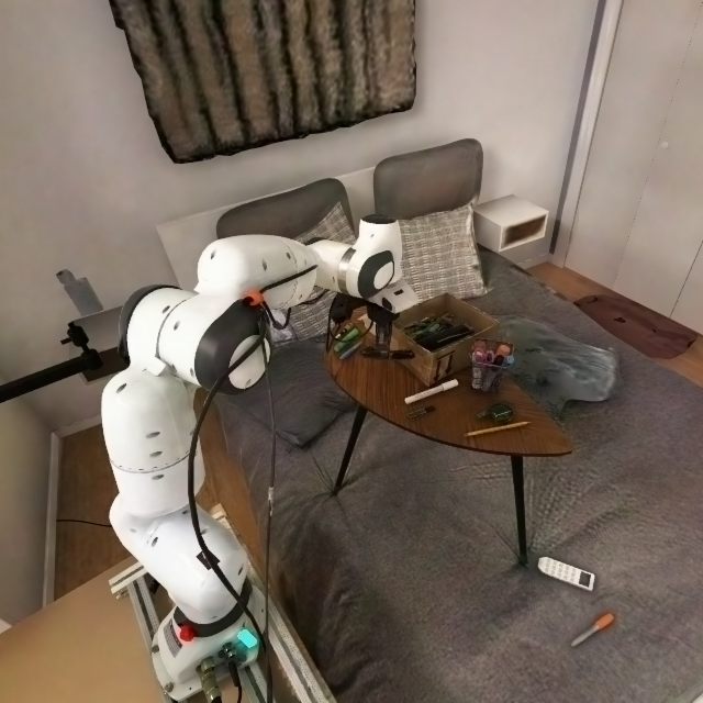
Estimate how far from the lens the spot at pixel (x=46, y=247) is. 1.91 meters
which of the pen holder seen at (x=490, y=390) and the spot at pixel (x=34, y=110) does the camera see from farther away The spot at pixel (x=34, y=110)
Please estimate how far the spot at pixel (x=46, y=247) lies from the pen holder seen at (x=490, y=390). 1.87 meters
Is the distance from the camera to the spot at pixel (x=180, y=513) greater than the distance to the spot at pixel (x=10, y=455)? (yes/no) No
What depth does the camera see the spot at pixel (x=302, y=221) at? 2.02 meters
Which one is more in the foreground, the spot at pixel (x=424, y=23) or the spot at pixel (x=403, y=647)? The spot at pixel (x=403, y=647)
